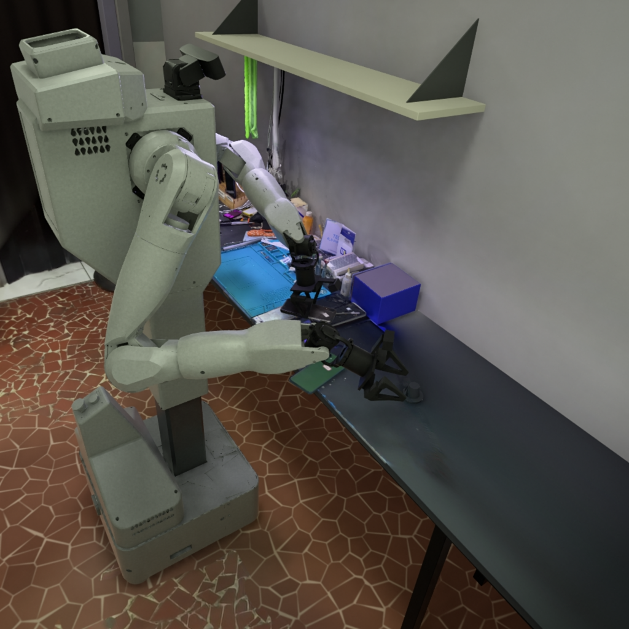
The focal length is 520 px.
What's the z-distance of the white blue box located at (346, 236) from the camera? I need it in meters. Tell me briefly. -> Looks like 1.89 metres.
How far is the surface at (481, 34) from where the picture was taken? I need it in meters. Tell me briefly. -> It's roughly 1.27 metres from the lens.
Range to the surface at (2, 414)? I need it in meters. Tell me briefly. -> The depth is 2.30 metres.
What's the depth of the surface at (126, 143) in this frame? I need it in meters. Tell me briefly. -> About 1.13 metres from the camera.
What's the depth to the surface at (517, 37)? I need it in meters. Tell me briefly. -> It's 1.20 metres away.
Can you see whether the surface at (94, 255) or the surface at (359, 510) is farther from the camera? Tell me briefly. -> The surface at (359, 510) is deeper.
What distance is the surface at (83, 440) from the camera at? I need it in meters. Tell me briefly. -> Its depth is about 1.54 metres.
